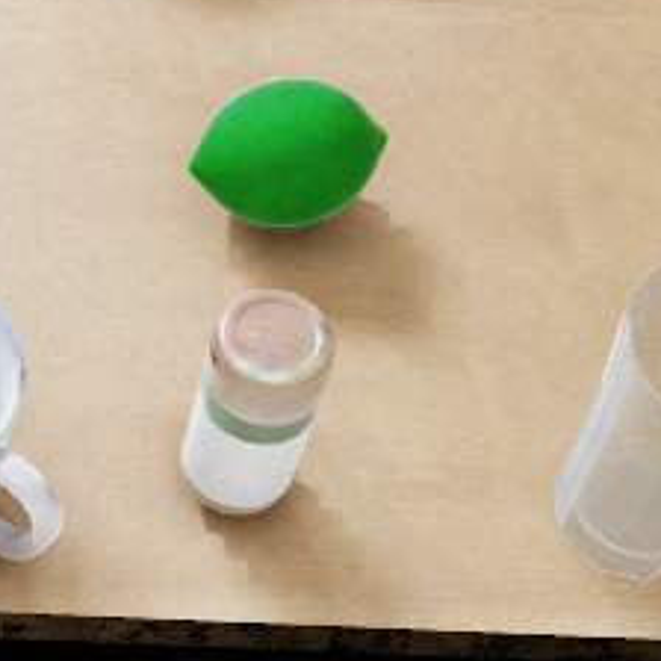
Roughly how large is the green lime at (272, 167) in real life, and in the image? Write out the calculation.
Physical size ≈ 7.6 cm
Opposite edges: (228, 212), (347, 93)
Size in pixels = √((347 - 228)² + (212 - 93)²) = 168 px
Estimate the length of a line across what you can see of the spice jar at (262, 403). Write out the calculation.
Physical size ≈ 4.6 cm
Opposite edges: (201, 383), (312, 420)
Size in pixels = √((312 - 201)² + (420 - 383)²) = 117 px
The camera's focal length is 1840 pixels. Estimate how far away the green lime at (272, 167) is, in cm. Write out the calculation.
Depth = focal length · physical size / size in pixels = 1840 · 7.6 / 168 = 83.2 cm
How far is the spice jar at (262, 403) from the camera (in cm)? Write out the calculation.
Depth = focal length · physical size / size in pixels = 1840 · 4.6 / 117 = 72.3 cm
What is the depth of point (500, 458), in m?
0.824
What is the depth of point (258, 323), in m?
0.712
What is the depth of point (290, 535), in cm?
79.2
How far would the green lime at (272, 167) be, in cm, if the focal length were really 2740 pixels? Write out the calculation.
Depth = focal length · physical size / size in pixels = 2740 · 7.6 / 168 = 124.0 cm
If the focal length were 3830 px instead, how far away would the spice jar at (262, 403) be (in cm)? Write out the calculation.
Depth = focal length · physical size / size in pixels = 3830 · 4.6 / 117 = 150.6 cm
